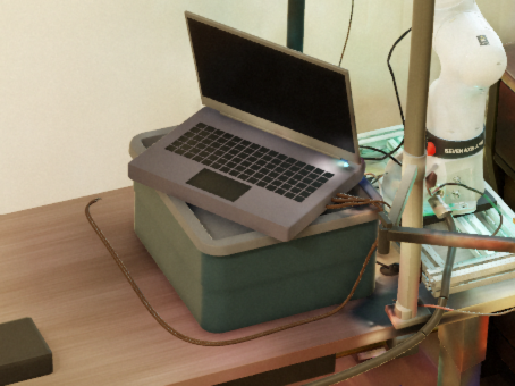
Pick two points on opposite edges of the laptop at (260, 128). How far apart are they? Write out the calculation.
Actual size ≈ 32.0 cm
Edge pixels: (227, 219), (290, 48)
Size in the image = sqrt((290 - 227)^2 + (219 - 48)^2) = 182 px
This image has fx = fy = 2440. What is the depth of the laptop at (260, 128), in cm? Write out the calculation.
Depth = focal length * actual size / size in the image = 2440 * 32.0 / 182 = 429.0 cm
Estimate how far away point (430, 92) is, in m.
4.584
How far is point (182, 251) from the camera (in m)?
4.387
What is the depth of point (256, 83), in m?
4.423
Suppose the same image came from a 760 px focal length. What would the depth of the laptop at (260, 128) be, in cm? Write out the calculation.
Depth = focal length * actual size / size in the image = 760 * 32.0 / 182 = 133.6 cm
